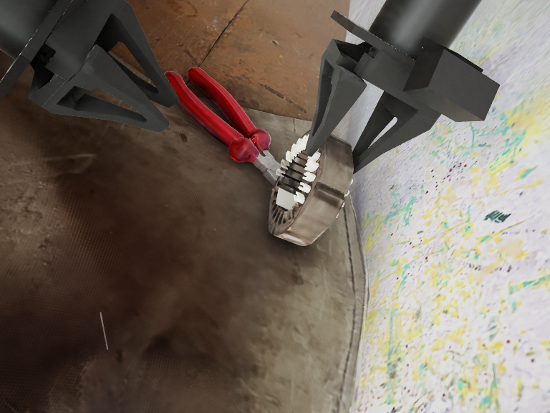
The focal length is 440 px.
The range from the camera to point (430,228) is 37.8 cm.
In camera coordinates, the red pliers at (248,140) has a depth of 44.0 cm.
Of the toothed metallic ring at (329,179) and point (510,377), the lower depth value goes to point (510,377).
